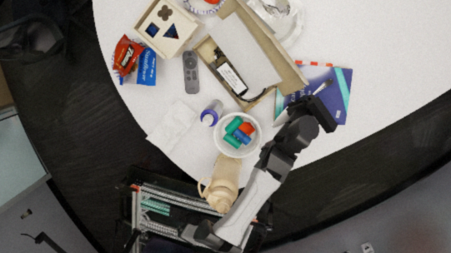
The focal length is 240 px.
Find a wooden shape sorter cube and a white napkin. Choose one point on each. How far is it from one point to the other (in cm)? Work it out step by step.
Wooden shape sorter cube: pixel (175, 13), depth ≈ 62.1 cm
White napkin: pixel (182, 121), depth ≈ 81.8 cm
Difference across the image ≈ 30.8 cm
Depth difference = 81.8 - 62.1 = 19.7 cm
Total distance = √(difference across the image² + depth difference²) = √(30.8² + 19.7²) = 36.6 cm
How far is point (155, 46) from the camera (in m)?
0.648
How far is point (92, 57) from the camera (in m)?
1.659
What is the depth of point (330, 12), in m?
0.678
